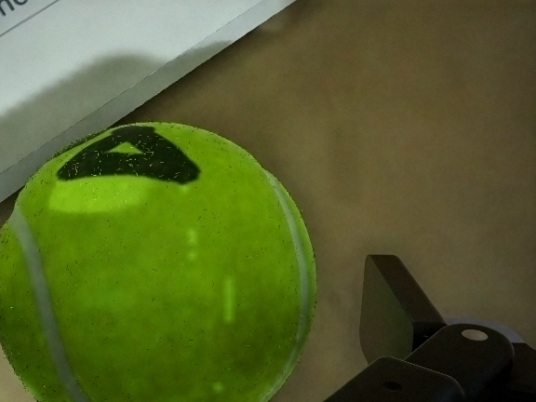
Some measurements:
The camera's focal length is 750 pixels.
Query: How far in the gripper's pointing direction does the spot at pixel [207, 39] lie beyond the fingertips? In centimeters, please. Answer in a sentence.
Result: Measured along the approach axis, the fingertips are short of the spot at pixel [207, 39] by 3.0 centimeters.
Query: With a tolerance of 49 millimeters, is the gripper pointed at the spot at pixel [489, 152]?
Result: No.
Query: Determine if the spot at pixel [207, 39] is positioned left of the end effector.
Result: No.
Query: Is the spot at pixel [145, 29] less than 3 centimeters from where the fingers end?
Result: No.
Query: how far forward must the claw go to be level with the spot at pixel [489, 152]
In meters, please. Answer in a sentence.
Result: Projected onto the approach axis, the distance from the fingertips to the spot at pixel [489, 152] comes to 0.024 meters.
